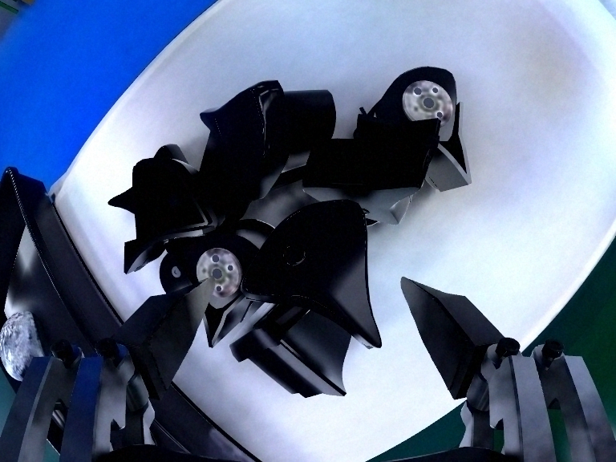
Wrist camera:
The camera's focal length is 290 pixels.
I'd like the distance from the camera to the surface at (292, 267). 117 mm
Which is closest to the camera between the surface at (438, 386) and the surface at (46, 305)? The surface at (438, 386)
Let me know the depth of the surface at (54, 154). 1133 mm
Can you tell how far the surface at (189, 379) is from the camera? 216 mm
